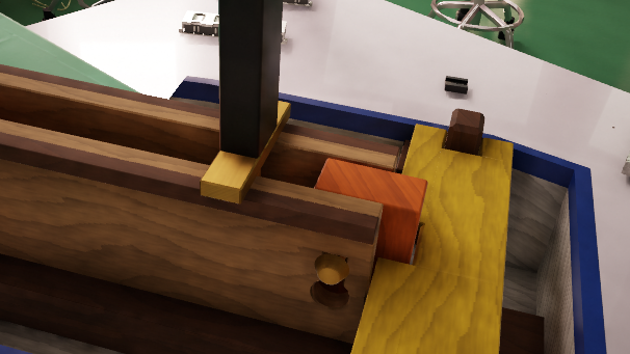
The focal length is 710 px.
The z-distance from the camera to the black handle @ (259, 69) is 15.3 cm.
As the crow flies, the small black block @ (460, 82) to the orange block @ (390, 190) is 58.7 cm.
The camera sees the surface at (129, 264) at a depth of 19.2 cm.
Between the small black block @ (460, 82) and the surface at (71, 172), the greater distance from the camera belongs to the small black block @ (460, 82).
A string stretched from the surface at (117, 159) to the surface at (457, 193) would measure 9.1 cm.
